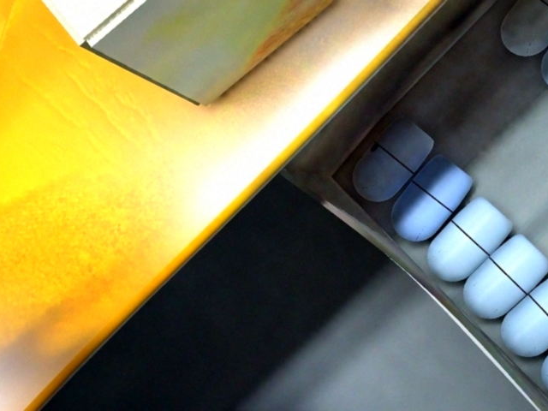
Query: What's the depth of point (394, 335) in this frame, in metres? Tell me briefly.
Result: About 1.44 m from the camera.
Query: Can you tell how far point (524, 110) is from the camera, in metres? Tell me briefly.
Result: 1.29 m or so.
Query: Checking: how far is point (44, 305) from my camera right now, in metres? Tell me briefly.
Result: Looks like 0.81 m.
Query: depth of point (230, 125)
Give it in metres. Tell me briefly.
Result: I'd estimate 0.78 m.
